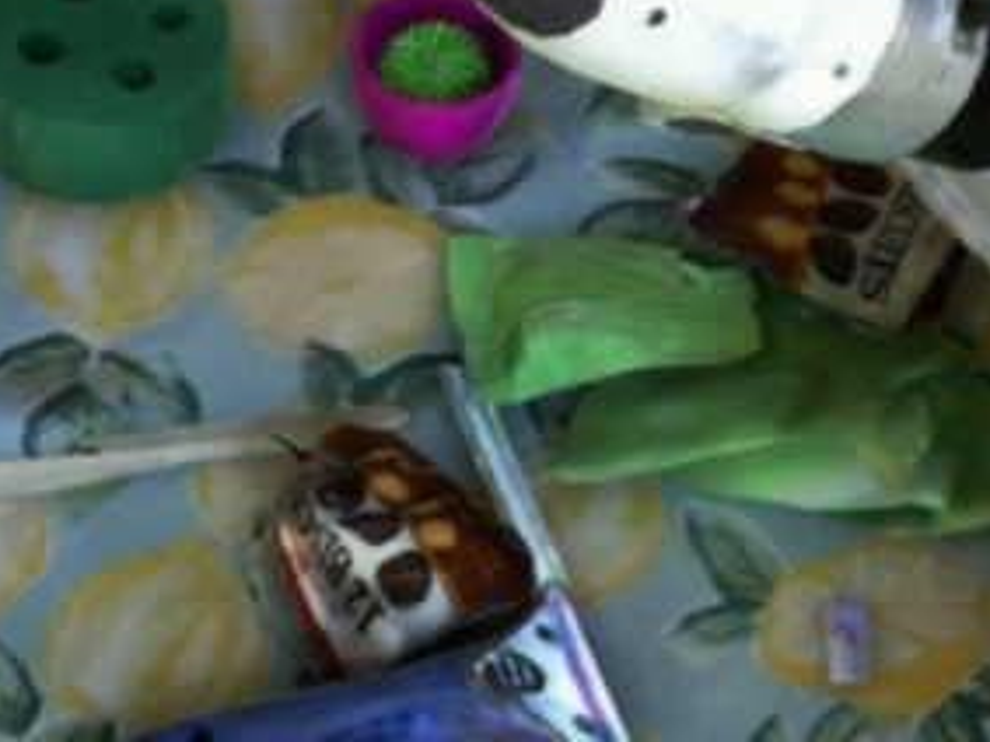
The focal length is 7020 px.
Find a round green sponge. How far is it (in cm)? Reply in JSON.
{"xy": [19, 82], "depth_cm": 236.4}
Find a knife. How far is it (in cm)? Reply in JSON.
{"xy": [155, 446], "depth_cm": 230.2}
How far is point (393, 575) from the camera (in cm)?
223.9
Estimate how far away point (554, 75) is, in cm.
244.6
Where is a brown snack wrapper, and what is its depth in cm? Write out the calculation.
Location: (344, 533)
Opposite edges: (278, 636), (444, 470)
Apparent size = sqrt((444 - 278)^2 + (636 - 470)^2) = 235 px
Real size ≈ 7.6 cm
Distance from the camera = focal length * real size / apparent size = 7020 * 7.6 / 235 = 227.0 cm
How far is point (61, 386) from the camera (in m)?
2.32
